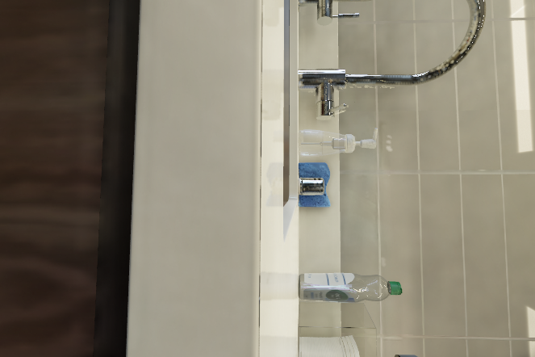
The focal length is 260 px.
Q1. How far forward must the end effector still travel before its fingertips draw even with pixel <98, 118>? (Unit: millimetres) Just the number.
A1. 10

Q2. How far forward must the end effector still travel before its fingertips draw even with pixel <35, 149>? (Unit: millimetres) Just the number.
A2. 9

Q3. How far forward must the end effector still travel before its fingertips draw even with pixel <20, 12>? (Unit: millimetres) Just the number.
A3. 21

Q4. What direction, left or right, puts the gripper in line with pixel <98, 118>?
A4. left

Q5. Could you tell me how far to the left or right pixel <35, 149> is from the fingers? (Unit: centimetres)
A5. left: 8.1

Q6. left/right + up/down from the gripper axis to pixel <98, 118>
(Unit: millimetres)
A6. left: 58, then up: 81

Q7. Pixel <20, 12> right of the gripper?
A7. No

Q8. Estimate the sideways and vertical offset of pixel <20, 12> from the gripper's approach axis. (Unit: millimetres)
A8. left: 90, then up: 120

